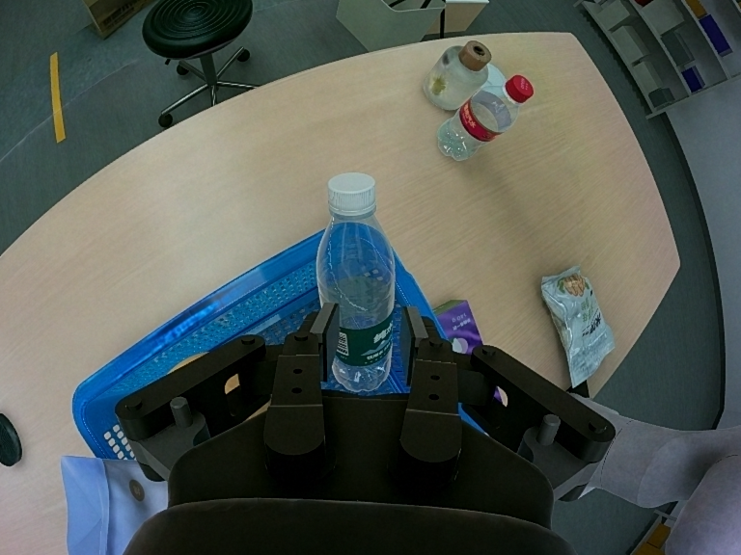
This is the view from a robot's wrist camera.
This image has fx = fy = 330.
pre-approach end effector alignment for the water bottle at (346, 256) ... 17 millimeters to the left, then 18 millimeters up
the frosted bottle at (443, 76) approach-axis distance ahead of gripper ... 292 millimeters
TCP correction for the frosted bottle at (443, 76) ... 92 millimeters to the right, then 222 millimeters up
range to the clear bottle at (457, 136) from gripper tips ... 317 millimeters
